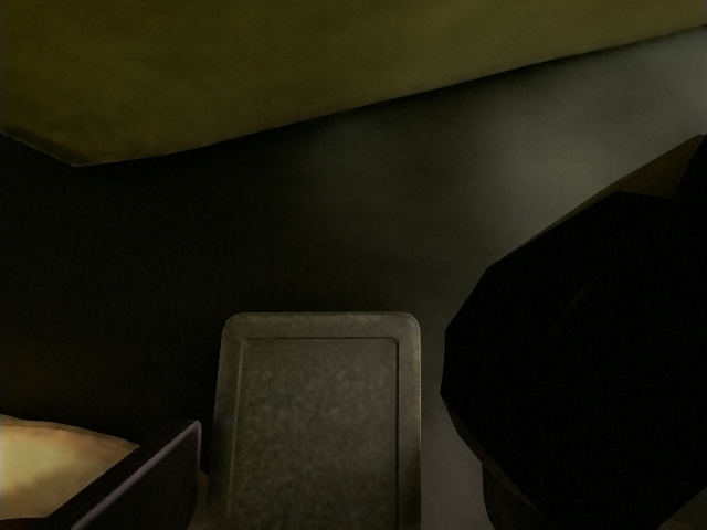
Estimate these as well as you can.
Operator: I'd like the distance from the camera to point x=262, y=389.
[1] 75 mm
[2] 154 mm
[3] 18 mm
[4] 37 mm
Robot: 1
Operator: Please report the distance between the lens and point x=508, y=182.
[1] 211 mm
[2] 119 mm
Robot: 2
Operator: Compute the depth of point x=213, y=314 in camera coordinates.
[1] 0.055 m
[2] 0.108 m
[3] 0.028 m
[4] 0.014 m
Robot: 2
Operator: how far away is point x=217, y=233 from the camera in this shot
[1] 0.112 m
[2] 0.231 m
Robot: 1
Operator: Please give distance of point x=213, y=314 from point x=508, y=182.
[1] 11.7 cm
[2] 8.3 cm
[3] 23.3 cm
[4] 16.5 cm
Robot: 1
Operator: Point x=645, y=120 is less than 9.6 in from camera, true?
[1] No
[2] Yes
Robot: 2
